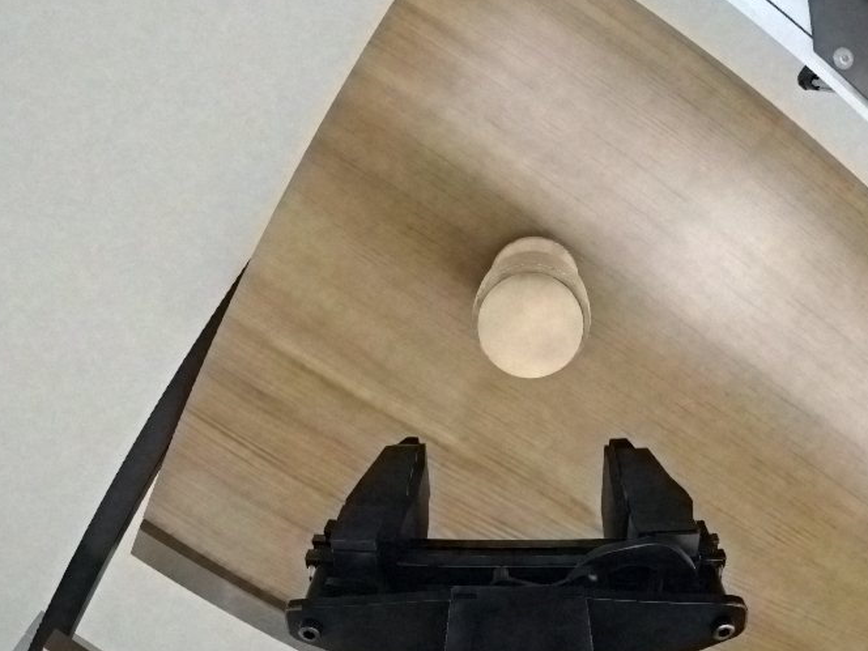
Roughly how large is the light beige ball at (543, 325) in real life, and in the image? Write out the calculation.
Actual size ≈ 4.0 cm
Endpoints: (477, 325), (583, 325)
Size in pixels = 583 - 477 = 106 px
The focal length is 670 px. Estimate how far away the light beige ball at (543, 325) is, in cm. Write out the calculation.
Depth = focal length · actual size / size in pixels = 670 · 4.0 / 106 = 25.3 cm
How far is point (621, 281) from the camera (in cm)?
31.5
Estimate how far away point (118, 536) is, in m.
0.346
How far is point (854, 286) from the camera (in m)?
0.309
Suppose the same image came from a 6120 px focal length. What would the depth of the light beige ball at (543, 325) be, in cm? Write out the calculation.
Depth = focal length · actual size / size in pixels = 6120 · 4.0 / 106 = 230.9 cm
